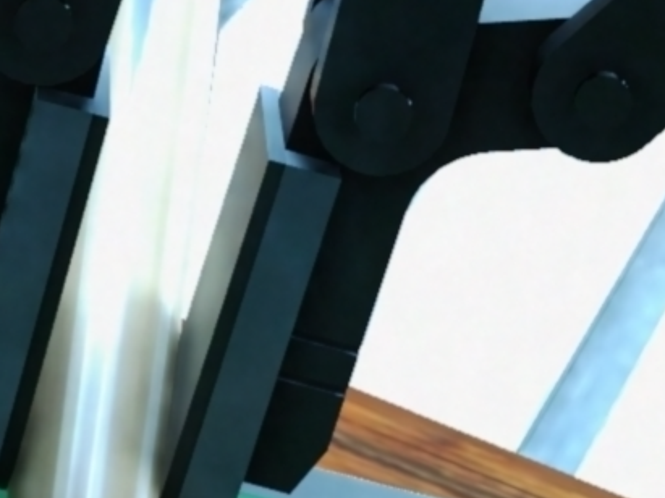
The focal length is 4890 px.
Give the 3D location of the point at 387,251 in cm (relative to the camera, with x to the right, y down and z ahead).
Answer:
(0.5, 0.0, 43.1)

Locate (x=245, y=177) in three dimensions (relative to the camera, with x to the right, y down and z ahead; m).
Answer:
(-0.008, -0.006, 0.436)

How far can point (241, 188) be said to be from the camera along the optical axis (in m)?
0.436

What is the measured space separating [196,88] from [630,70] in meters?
0.068

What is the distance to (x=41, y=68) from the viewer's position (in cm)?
41.9

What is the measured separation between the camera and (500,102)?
0.427 meters

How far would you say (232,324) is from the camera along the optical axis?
42.8cm

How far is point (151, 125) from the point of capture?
18.39 inches

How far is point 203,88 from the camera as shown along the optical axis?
1.571ft

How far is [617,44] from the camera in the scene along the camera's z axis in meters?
0.420

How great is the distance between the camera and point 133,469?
0.430 meters

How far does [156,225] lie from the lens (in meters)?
0.456

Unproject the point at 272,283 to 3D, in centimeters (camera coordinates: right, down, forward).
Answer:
(-0.5, 0.3, 42.7)
